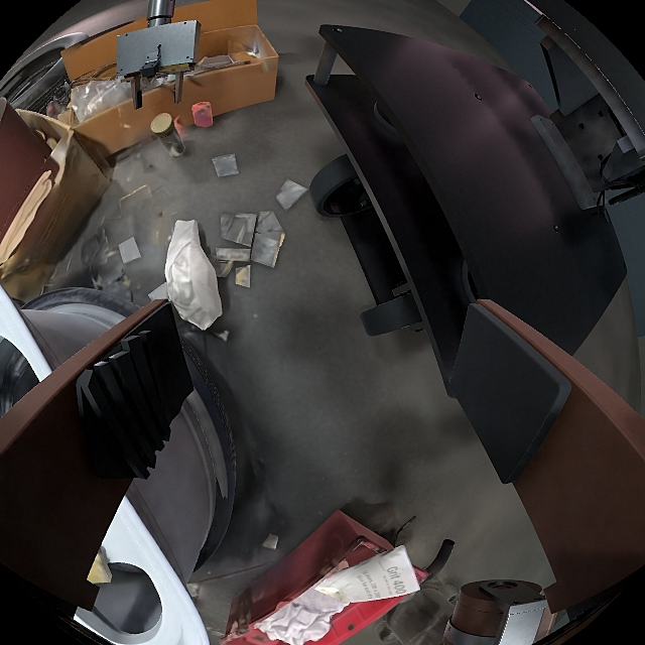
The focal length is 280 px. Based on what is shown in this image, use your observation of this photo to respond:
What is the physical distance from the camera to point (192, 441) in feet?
0.966

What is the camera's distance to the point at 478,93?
23.8 cm

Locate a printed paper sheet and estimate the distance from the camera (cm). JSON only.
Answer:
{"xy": [350, 585], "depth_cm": 36.4}

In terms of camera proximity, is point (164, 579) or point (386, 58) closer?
point (164, 579)

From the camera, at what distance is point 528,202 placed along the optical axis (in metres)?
0.220

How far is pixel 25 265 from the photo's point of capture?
32.5 centimetres

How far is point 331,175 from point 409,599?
100.6 cm

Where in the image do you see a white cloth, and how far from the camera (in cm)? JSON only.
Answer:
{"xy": [196, 304], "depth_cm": 39.9}

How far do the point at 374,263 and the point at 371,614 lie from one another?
2.498 feet

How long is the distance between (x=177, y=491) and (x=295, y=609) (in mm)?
495

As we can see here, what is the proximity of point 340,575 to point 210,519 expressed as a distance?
0.887 feet

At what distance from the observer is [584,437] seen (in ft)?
0.084

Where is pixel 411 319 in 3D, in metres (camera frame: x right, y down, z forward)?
(0.131, -0.004, 0.394)

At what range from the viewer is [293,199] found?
1.827 feet

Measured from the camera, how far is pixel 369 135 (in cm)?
28.7

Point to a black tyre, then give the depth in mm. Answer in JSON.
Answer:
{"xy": [219, 415], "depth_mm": 376}

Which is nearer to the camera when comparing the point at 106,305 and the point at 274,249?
the point at 106,305

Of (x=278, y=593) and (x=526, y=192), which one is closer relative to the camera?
(x=526, y=192)

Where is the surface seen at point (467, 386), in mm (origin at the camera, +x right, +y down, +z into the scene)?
(36, 16, 62)

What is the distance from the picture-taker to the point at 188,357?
1.265ft
